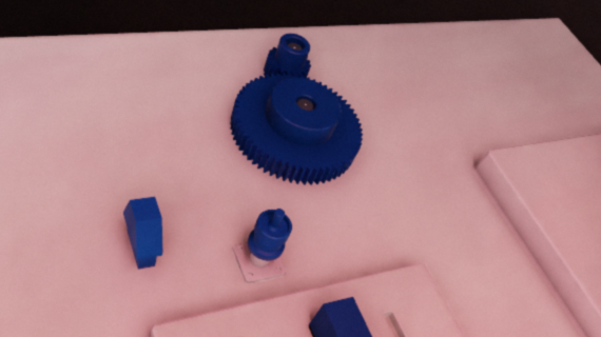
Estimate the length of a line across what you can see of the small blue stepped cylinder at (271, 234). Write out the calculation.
Real span ~ 1.3 cm
Endpoints: (254, 226), (285, 241)
Apparent span = sqrt((285 - 254)**2 + (241 - 226)**2) = 34 px
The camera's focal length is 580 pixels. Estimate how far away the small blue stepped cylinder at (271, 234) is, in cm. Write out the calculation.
Distance = focal length * real span / apparent span = 580 * 1.3 / 34 = 22.2 cm
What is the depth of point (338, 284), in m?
0.22
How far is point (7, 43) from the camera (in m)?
0.26
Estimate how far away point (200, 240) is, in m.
0.23
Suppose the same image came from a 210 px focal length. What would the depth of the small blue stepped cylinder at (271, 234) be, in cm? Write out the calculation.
Distance = focal length * real span / apparent span = 210 * 1.3 / 34 = 8.0 cm
